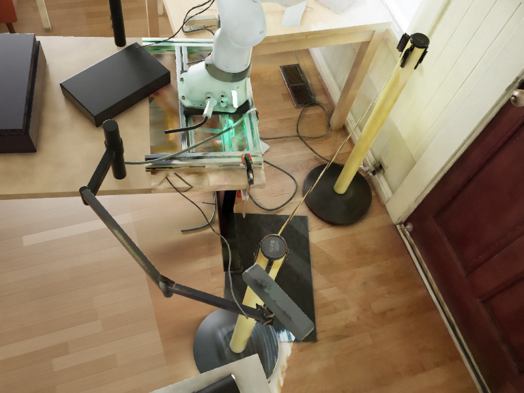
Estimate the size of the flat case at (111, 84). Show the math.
True size ≈ 29.7 cm
Edges: (75, 107), (155, 58)
Apparent size = √((155 − 75)² + (107 − 58)²) = 94 px
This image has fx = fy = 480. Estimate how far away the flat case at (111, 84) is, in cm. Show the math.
Distance = focal length × true size ÷ apparent size = 480 × 29.7 ÷ 94 = 151.7 cm
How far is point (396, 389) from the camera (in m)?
1.990
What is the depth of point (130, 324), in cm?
197.5
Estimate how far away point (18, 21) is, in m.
2.733
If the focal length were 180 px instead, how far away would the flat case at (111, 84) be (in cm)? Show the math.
Distance = focal length × true size ÷ apparent size = 180 × 29.7 ÷ 94 = 56.9 cm
